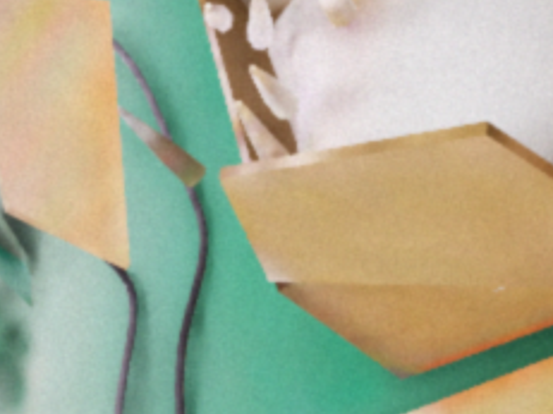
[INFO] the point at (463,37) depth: 35cm
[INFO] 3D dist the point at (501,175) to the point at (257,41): 18cm
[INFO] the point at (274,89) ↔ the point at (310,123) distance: 5cm
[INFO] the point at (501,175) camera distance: 22cm
